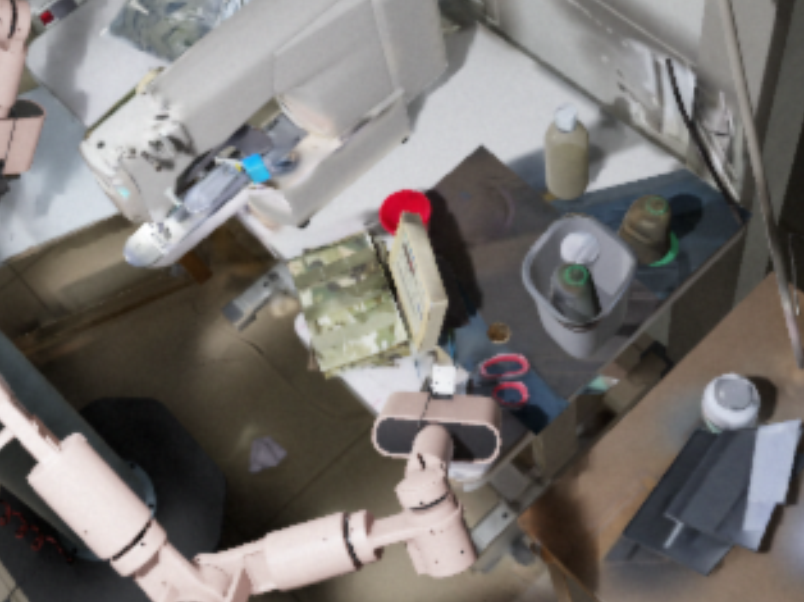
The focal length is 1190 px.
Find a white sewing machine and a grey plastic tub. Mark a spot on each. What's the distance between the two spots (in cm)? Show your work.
White sewing machine: pixel (318, 96), depth ≈ 171.7 cm
Grey plastic tub: pixel (595, 331), depth ≈ 157.8 cm
Gap across the image ≈ 49.1 cm
Depth gap = 171.7 − 157.8 = 13.9 cm
Distance = √(gap across the image² + depth gap²) = √(49.1² + 13.9²) = 51.0 cm
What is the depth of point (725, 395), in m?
1.615
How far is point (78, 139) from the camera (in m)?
2.364
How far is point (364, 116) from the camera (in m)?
1.808
